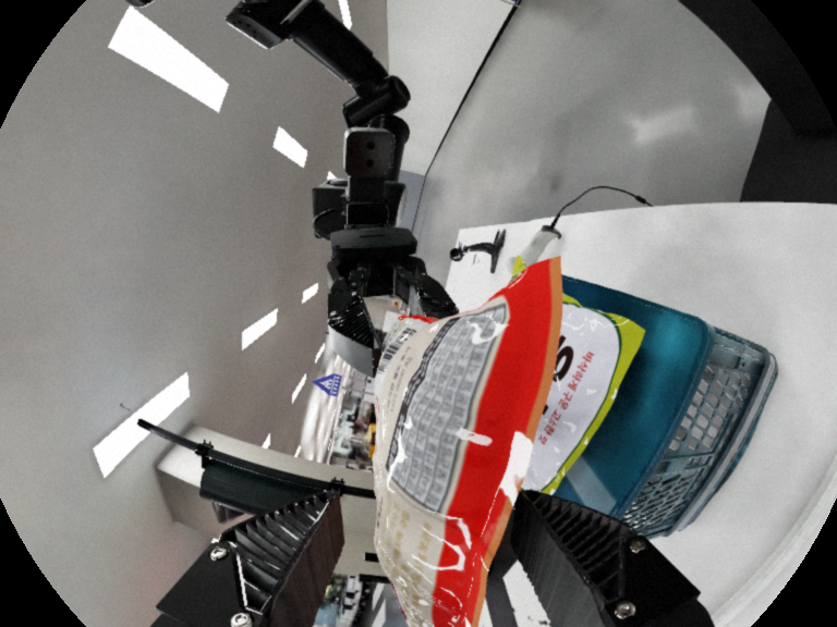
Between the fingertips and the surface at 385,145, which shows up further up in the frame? the surface at 385,145
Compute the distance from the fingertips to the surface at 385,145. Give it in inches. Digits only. 11.7
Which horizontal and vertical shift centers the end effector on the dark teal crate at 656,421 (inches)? 5.7 to the right, 0.4 up
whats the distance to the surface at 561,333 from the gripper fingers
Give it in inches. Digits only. 6.3
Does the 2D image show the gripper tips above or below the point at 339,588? above
